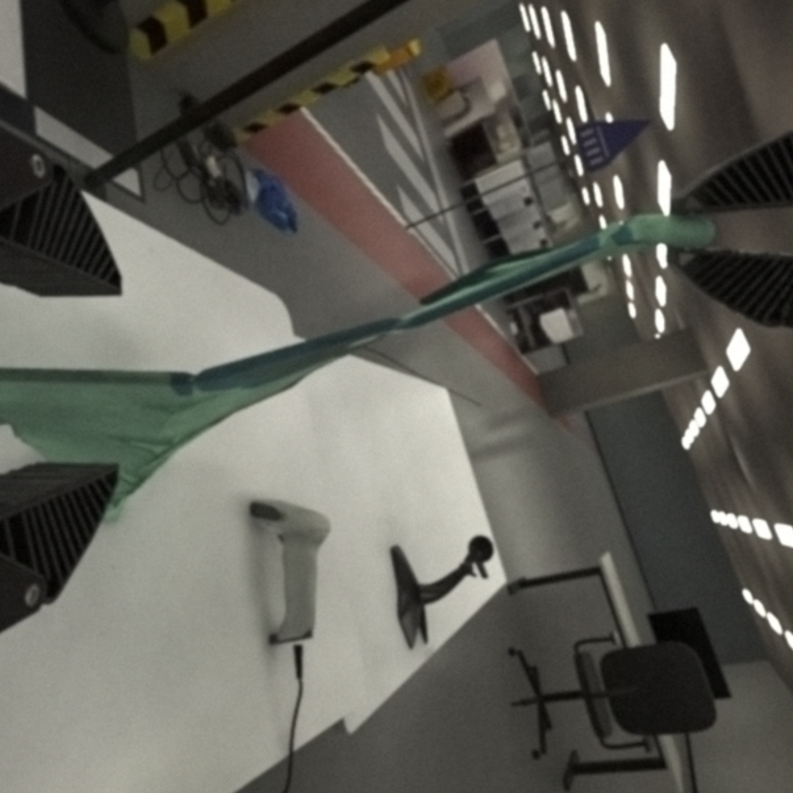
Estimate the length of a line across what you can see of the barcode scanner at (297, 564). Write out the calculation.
Actual size ≈ 14.6 cm
Endpoints: (288, 502), (308, 638)
Size in the image = √((308 - 288)² + (638 - 502)²) = 137 px
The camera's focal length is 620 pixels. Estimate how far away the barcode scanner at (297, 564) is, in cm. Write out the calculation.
Distance = focal length · actual size / size in the image = 620 · 14.6 / 137 = 66.1 cm
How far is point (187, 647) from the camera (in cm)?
57.8
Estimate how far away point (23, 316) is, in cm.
53.7
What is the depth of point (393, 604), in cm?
111.6
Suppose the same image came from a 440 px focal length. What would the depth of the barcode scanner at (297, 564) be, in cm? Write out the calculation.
Distance = focal length · actual size / size in the image = 440 · 14.6 / 137 = 46.9 cm
